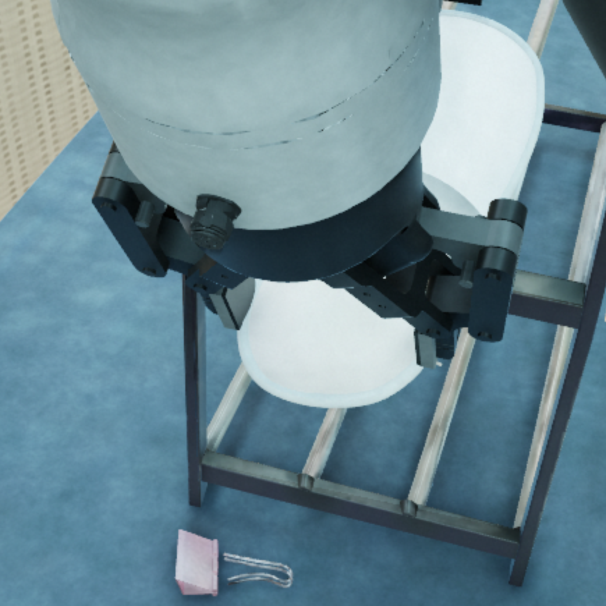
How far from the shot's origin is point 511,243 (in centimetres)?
35.7

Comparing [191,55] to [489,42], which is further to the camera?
[489,42]

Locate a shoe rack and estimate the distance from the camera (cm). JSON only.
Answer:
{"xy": [594, 257], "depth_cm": 47.5}

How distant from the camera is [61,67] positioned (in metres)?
1.40

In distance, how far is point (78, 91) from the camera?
144.7 centimetres

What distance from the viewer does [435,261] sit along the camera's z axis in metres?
0.41

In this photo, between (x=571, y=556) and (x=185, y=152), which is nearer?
(x=185, y=152)

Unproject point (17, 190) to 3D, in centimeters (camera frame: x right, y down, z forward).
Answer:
(-33.7, -13.3, 141.5)

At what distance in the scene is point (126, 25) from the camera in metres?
0.23

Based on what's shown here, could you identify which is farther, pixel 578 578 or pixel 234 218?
pixel 578 578

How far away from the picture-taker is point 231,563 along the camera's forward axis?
0.62 meters

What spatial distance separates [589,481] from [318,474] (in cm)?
16.0

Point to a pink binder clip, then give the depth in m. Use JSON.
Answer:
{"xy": [194, 548], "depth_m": 0.621}

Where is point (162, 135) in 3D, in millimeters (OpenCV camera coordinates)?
(-31, -37, 262)

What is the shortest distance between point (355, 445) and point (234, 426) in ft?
0.24

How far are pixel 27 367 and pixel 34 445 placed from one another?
0.07m

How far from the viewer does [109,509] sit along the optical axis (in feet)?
2.13

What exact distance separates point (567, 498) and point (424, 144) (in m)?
0.24

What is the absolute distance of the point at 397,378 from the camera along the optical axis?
44.3 centimetres
